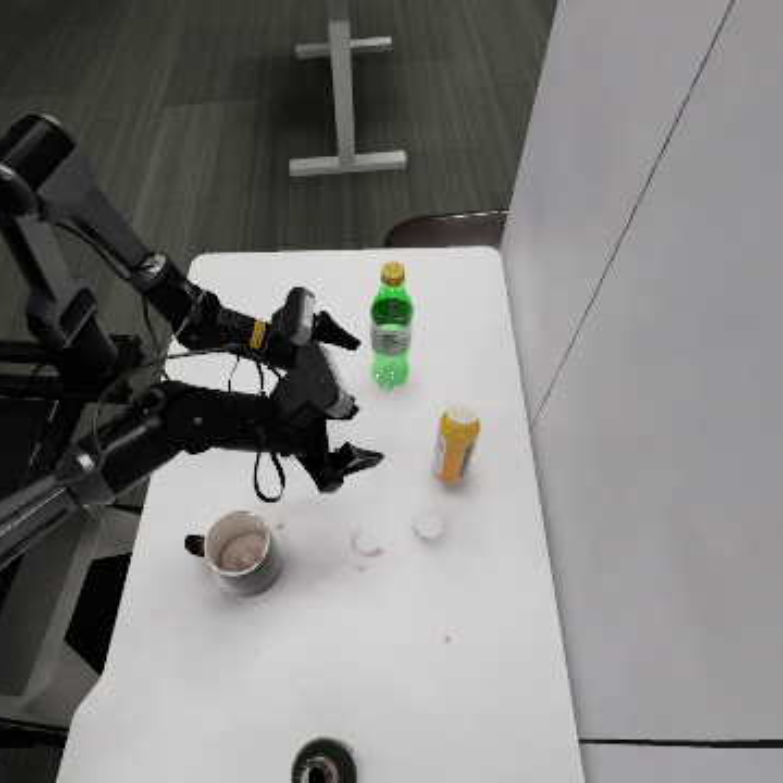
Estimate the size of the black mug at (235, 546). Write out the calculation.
Physical span ≈ 11.3 cm
Edges: (213, 524), (273, 584)
Span in pixels = √((273 − 213)² + (584 − 524)²) = 85 px
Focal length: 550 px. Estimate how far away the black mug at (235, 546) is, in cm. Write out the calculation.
Depth = focal length × physical span ÷ span in pixels = 550 × 11.3 ÷ 85 = 73.1 cm
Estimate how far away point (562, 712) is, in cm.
64.0
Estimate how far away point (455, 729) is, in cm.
64.0
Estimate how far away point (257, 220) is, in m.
2.284
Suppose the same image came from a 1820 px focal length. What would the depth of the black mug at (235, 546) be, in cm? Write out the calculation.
Depth = focal length × physical span ÷ span in pixels = 1820 × 11.3 ÷ 85 = 242.0 cm
